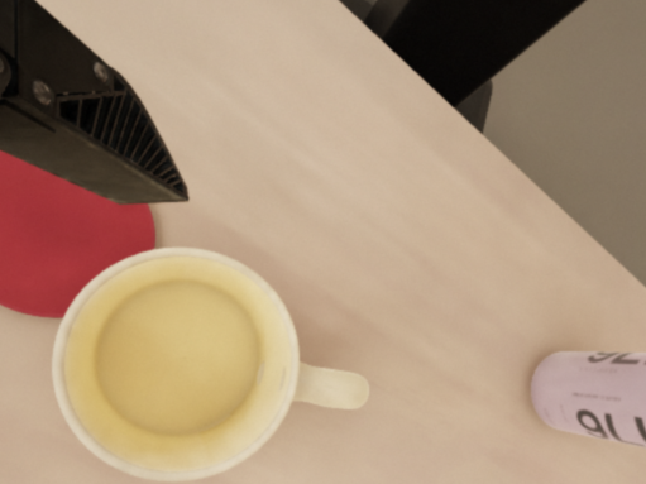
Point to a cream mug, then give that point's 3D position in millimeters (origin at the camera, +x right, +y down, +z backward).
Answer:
[147,375], at (-92, 77, -248)

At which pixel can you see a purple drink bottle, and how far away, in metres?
(620, 391), 0.250 metres

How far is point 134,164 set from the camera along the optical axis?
0.145m

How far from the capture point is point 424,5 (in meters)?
0.566

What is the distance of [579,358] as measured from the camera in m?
0.298

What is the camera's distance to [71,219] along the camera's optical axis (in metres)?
0.260

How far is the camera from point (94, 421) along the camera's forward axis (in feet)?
0.614

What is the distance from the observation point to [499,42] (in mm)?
571

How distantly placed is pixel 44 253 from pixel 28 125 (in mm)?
157

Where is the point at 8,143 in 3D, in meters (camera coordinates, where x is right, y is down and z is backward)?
(-0.076, -0.021, -0.130)

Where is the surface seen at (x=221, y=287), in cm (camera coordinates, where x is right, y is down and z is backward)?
(-5.3, 3.1, -26.1)

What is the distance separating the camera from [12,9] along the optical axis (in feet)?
0.368

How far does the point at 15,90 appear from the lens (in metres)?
0.109
